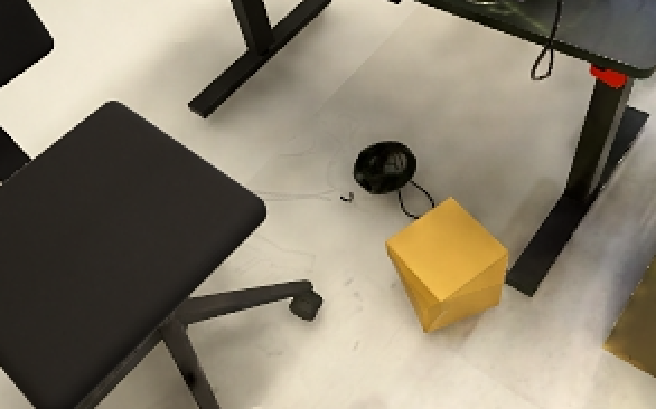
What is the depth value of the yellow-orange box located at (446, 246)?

1.21 meters.

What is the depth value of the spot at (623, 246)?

1.34 meters.

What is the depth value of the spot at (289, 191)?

1.58 meters.

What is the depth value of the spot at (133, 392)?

1.33 meters.

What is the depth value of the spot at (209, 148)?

1.71 meters.

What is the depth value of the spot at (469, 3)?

0.82 meters.

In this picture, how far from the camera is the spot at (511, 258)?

1.36 meters.

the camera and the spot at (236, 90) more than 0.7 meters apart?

Yes.

